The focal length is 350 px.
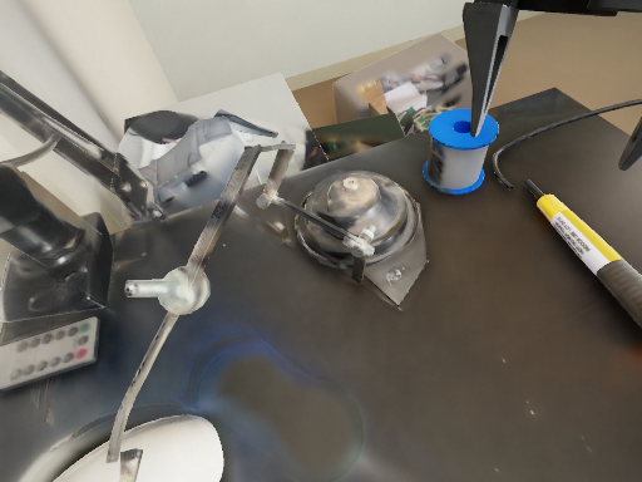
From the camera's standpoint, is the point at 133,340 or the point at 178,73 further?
the point at 178,73

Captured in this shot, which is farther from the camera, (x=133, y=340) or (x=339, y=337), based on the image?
(x=133, y=340)

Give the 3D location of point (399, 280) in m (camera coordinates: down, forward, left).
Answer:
(0.031, 0.278, -0.061)

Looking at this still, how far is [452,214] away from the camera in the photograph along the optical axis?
0.314 metres

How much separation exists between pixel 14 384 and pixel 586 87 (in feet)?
6.903

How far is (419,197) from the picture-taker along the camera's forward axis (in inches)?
13.03

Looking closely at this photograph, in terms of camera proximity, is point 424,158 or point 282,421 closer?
point 282,421

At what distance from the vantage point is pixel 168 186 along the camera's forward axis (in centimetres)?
52.8

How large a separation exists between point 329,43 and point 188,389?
1.914 metres

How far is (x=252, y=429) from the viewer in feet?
0.754

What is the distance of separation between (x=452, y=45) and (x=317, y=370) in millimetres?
1560

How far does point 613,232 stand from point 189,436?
34.1 cm

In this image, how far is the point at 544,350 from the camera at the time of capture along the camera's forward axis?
0.770ft

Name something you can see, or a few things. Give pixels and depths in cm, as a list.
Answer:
- small remote control (42, 354): 27.7 cm
- solder spool (465, 153): 29.4 cm
- round metal stand (354, 237): 21.9 cm
- soldering iron (630, 291): 23.0 cm

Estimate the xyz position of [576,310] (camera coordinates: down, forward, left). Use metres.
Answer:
(0.049, 0.248, -0.179)

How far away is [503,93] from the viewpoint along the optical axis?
1.648 m

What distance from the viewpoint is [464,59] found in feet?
4.435

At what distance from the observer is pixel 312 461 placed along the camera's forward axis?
0.215 metres
